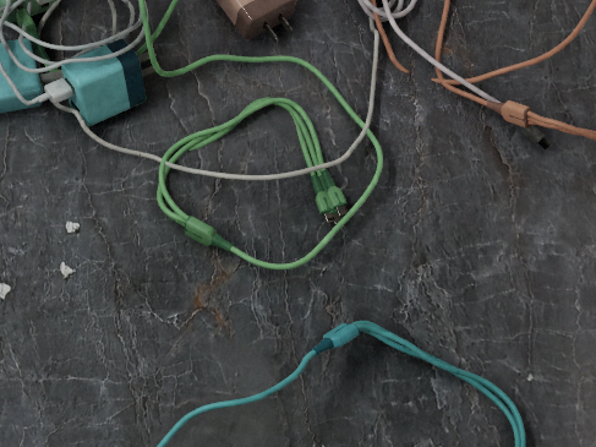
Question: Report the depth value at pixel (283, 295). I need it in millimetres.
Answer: 976 millimetres

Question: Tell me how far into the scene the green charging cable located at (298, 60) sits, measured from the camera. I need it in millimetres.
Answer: 1043 millimetres

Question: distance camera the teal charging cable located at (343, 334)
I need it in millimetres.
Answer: 934 millimetres

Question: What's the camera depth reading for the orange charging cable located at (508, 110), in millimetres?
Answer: 1024 millimetres

